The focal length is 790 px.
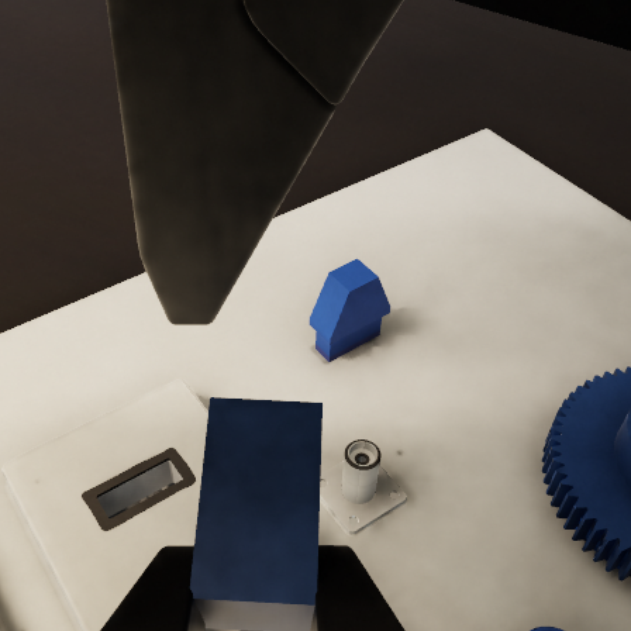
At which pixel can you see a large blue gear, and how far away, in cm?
[614,499], 18.2 cm

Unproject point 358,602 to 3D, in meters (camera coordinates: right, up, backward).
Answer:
(0.004, -0.026, -0.071)

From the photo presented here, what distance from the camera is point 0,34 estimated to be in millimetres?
369

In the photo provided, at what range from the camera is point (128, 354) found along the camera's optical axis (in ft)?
0.729

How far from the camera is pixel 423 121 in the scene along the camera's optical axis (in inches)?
12.72

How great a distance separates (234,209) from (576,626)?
15.5 cm

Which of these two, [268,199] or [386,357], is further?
[386,357]

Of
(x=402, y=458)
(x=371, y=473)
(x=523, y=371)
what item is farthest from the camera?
(x=523, y=371)

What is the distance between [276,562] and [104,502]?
12.0 centimetres

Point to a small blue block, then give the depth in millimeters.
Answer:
(347, 316), 211 millimeters

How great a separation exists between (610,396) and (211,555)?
15.4 cm

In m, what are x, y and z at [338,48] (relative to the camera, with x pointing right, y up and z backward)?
(0.001, 0.012, -0.035)

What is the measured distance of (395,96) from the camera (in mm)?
337

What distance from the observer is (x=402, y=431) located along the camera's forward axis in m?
0.206

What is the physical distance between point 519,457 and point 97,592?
107 millimetres

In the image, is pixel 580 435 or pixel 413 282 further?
pixel 413 282

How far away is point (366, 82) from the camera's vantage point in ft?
1.129

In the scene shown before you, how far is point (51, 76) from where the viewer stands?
1.124 feet

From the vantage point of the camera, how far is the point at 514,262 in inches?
10.01
